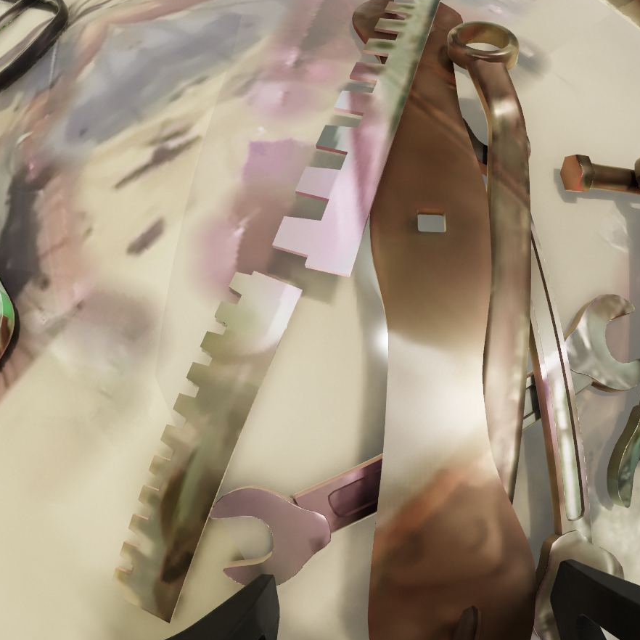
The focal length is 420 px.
left-right and up-down from the gripper axis to the large rusty flat wrench @ (433, 483): right by 0.3 centimetres / up by 2.5 centimetres
gripper advance to level with the toothed metal strip @ (191, 461): 2.5 centimetres
the long notched metal strip @ (375, 138) from fingertips, gripper axes: left by 1.0 centimetres / up by 11.5 centimetres / forward by 5.7 centimetres
point (236, 554) separation from fingertips: 5.3 centimetres
horizontal and vertical fingertip correction for the toothed metal strip @ (191, 461): left by 6.1 centimetres / up by 2.2 centimetres
